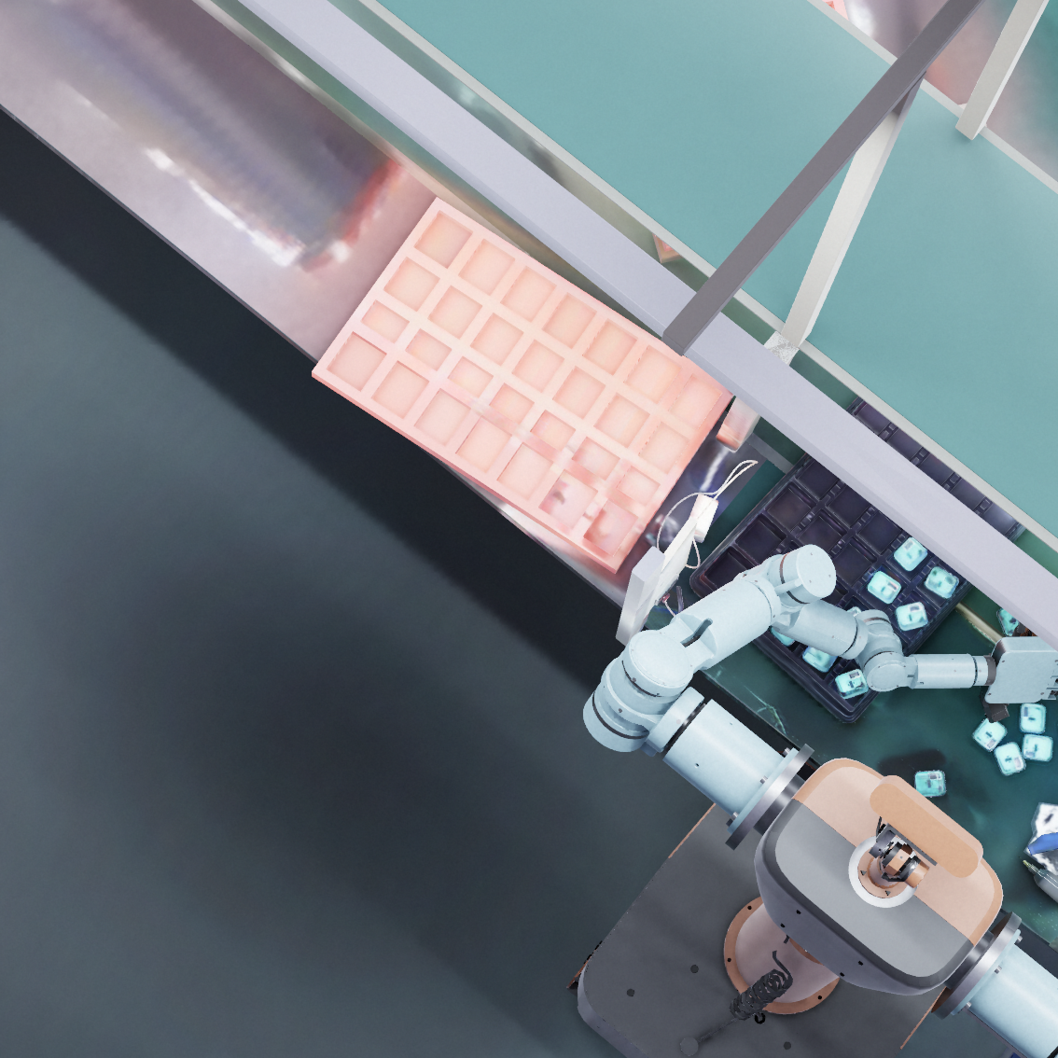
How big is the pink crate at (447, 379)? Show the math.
True size ~ 53.8 cm
Opposite edges: (374, 285), (675, 482)
Size in pixels = sqrt((675 - 374)**2 + (482 - 285)**2) = 360 px
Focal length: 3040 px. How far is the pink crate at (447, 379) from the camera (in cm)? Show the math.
Distance = focal length * true size / size in pixels = 3040 * 53.8 / 360 = 454.3 cm
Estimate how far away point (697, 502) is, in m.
4.452
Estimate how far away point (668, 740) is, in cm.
392.6
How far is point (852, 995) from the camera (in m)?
4.797
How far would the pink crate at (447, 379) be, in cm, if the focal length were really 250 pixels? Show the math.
Distance = focal length * true size / size in pixels = 250 * 53.8 / 360 = 37.4 cm
